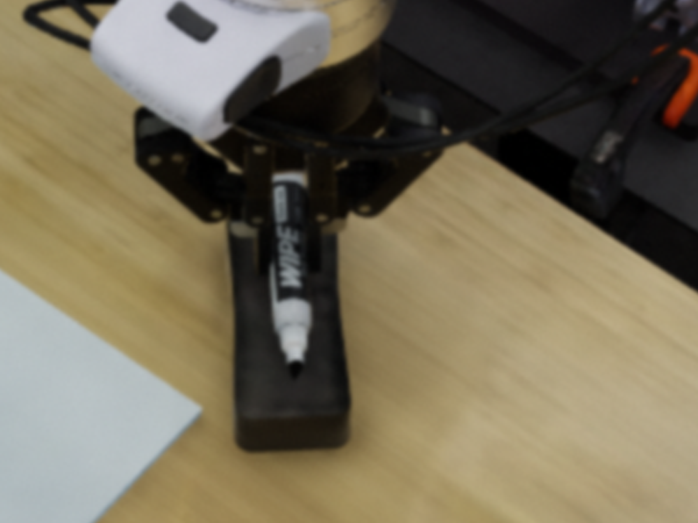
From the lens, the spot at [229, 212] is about 1.58 m away.
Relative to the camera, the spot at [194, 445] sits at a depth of 1.63 m.
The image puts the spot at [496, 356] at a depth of 1.67 m.
